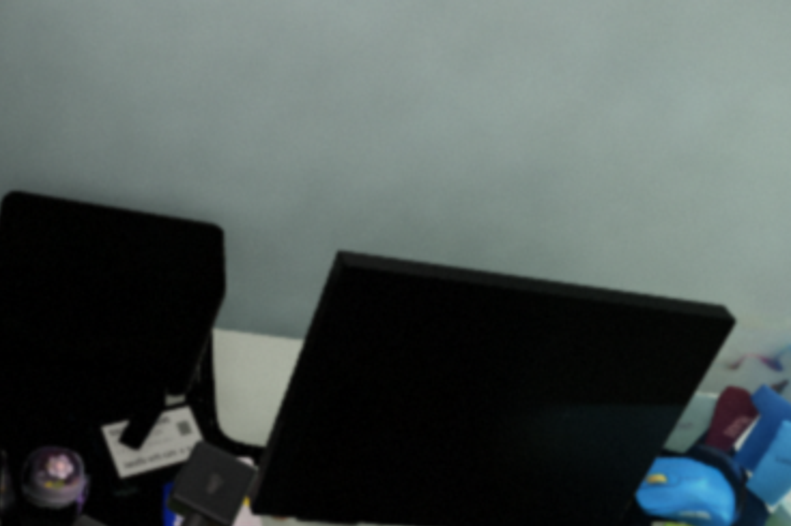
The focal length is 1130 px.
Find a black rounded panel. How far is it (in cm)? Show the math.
Position in the image: (142, 297)
Opposite edges: (91, 371), (120, 208)
Apparent span = √((120 - 91)² + (371 - 208)²) = 166 px
Physical span ≈ 15.2 cm
Depth = focal length · physical span / apparent span = 1130 · 15.2 / 166 = 103.5 cm
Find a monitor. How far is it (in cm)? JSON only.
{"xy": [531, 370], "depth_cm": 87.4}
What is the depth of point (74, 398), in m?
1.00
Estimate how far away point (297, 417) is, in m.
0.86
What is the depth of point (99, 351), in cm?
101.2
